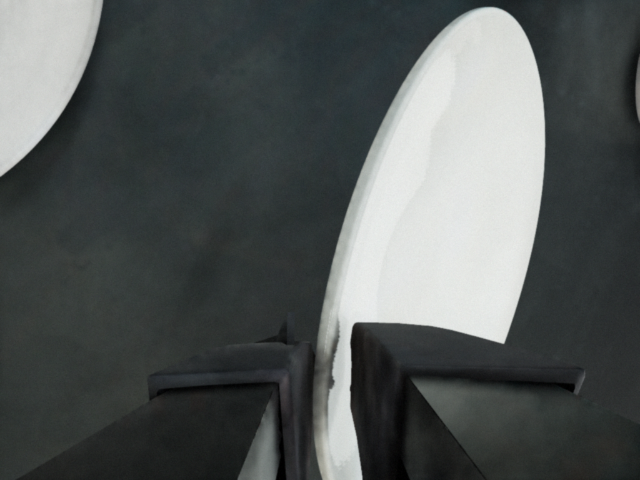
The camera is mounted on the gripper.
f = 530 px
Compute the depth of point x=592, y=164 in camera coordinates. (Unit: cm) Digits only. 31.5
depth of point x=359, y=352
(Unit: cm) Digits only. 6.8
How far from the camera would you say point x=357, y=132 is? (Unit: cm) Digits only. 19.8
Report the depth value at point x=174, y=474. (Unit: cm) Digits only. 3.1
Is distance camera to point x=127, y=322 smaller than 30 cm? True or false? True
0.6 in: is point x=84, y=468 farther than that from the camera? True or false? True
